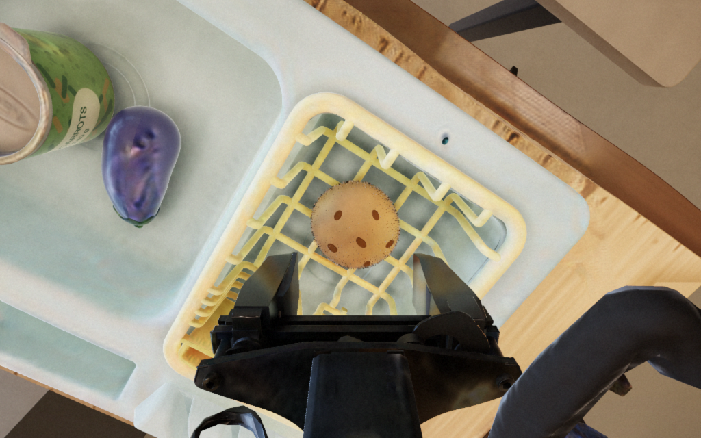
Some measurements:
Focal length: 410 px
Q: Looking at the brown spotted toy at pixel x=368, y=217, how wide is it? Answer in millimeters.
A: 51
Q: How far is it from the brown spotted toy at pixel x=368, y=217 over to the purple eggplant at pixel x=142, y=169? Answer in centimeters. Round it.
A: 13
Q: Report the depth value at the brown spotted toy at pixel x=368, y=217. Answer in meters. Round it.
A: 0.23
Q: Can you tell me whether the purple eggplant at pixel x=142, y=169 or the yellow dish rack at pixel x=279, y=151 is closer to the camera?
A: yellow dish rack
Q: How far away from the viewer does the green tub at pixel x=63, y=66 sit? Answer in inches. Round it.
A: 8
